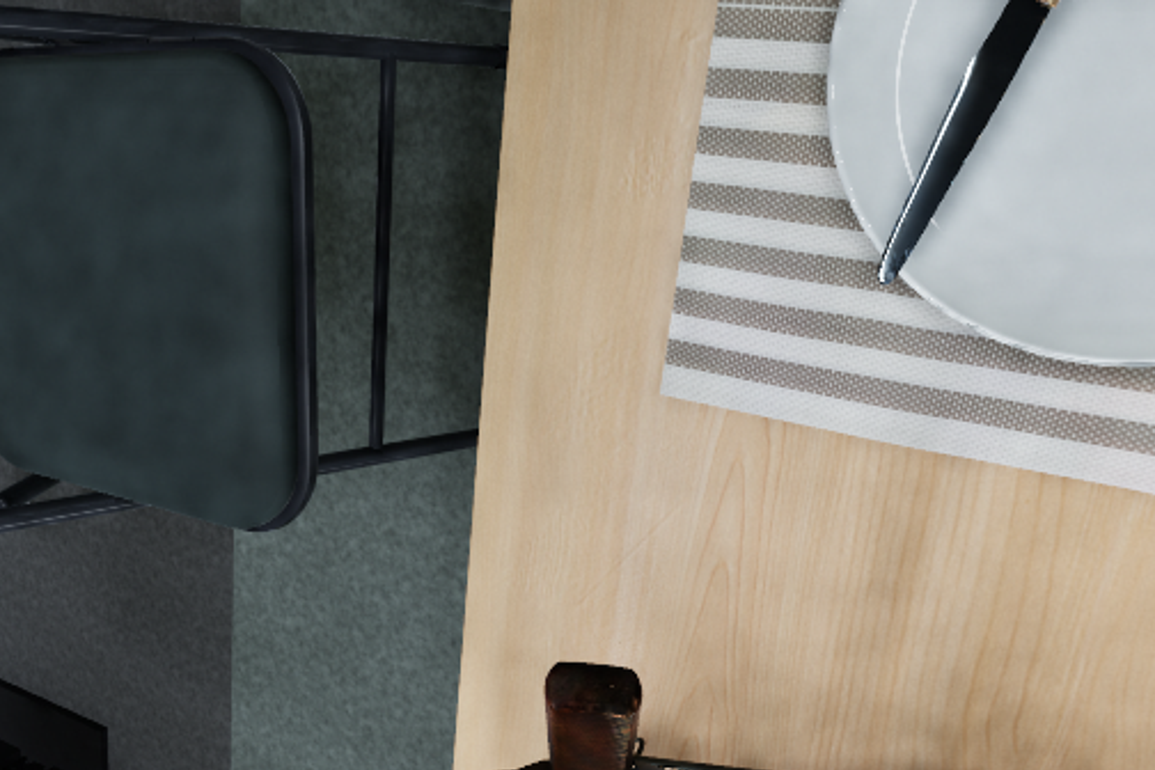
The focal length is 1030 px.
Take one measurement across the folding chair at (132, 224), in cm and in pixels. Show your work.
True size ≈ 40.5 cm
Endpoints: (132, 16), (132, 508)
Size in the image = 508 - 16 = 492 px
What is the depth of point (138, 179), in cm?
77.7
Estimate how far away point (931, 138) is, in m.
0.377
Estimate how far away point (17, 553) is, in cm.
166.3
